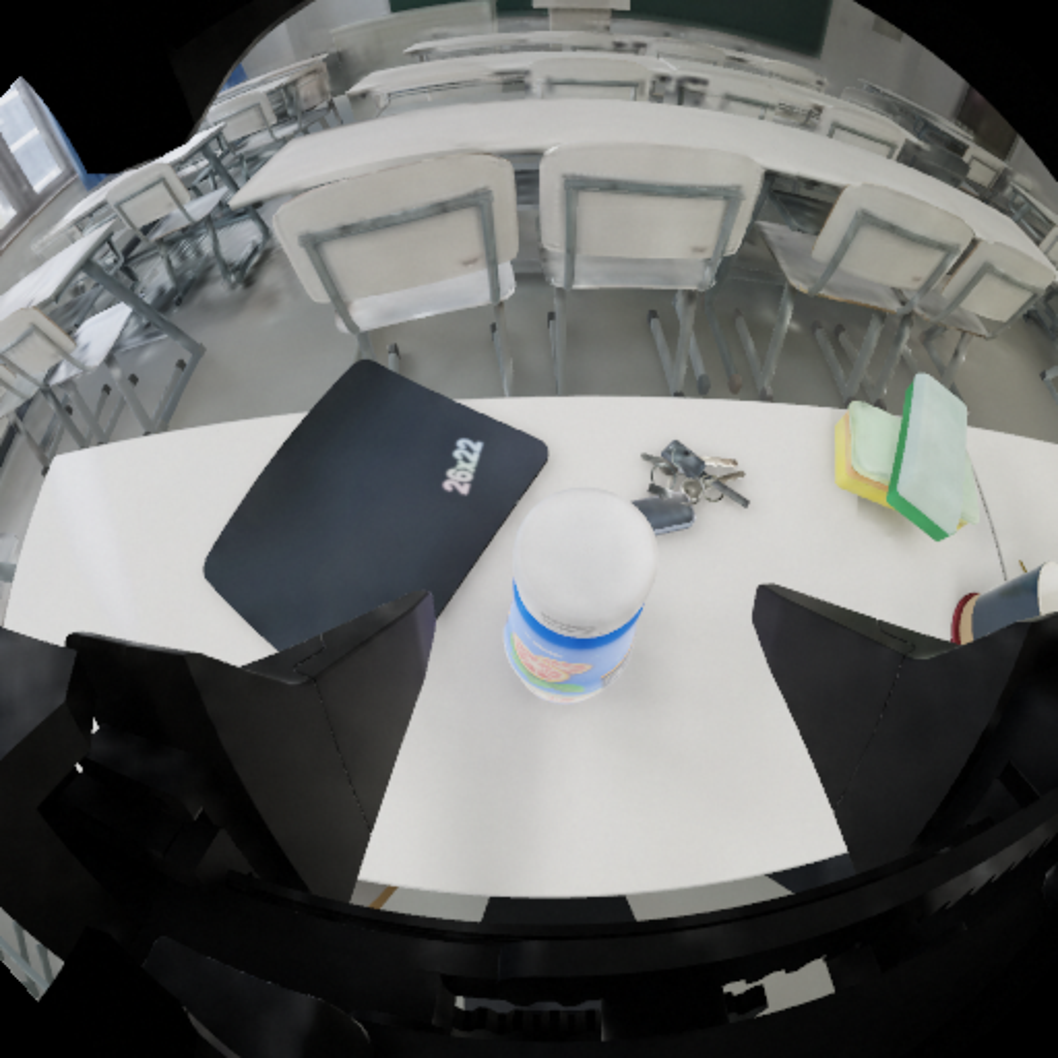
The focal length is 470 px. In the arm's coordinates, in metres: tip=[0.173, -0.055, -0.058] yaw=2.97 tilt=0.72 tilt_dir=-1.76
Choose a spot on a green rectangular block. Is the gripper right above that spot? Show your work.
Green rectangular block: pixel (926, 507)
Where the gripper would land: (595, 618)
Gap right in the picture ≈ 0.287 m
Gap up in the picture ≈ 0.097 m
Picture right, in the arm's axes = (cos(yaw), sin(yaw)) = (cos(2.97), sin(2.97)) = (-0.985, 0.171)
Picture up, in the arm's axes = (-sin(yaw), cos(yaw)) = (-0.171, -0.985)
Move = gap right * picture right + gap up * picture up = 0.287 * (-0.985, 0.171) + 0.097 * (-0.171, -0.985) = (-0.299, -0.046) m
Target = tip + move = (0.173, -0.055) + (-0.299, -0.046) = (-0.126, -0.101) m
Length of the move = sqrt((-0.299)^2 + (-0.046)^2) = 0.303 m
Lined up (within 0.02 m)? 0.303 >= 0.02, so no
